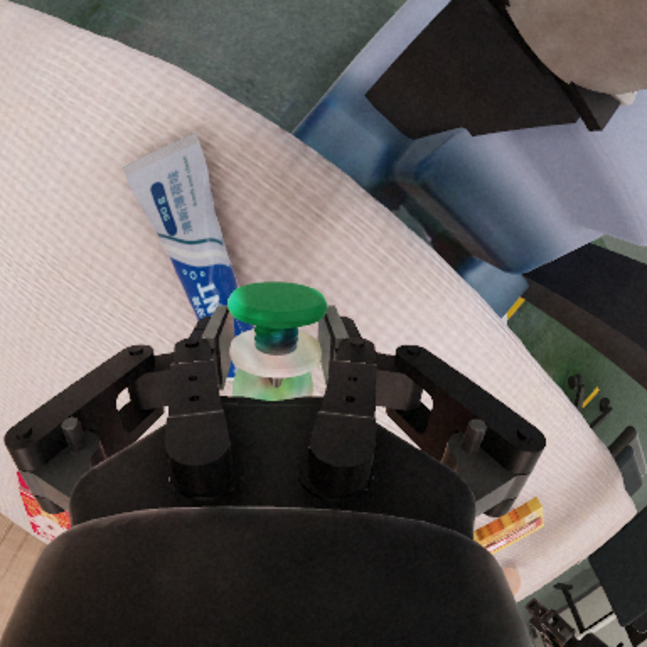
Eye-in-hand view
Q: am I lined up on the toothpaste tube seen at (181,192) to within 4 centimetres
A: No.
Q: I need the approach-axis distance from the fingertips to the toothpaste tube. Round it. Answer in a sentence.
A: Measured along the approach axis, the fingertips are short of the toothpaste tube by 8 centimetres.
